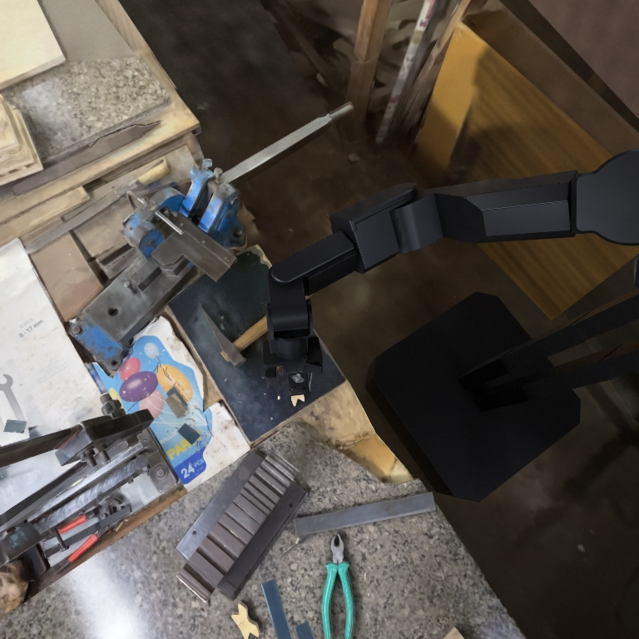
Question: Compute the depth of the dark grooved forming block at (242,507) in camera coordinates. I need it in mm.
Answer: 737

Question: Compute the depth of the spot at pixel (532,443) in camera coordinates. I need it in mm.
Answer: 1577

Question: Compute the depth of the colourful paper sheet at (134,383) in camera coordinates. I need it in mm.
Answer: 887

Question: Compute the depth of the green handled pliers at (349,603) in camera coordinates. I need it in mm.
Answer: 752

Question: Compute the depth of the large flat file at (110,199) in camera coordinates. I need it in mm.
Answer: 984

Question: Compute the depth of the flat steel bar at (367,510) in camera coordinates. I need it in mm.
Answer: 805

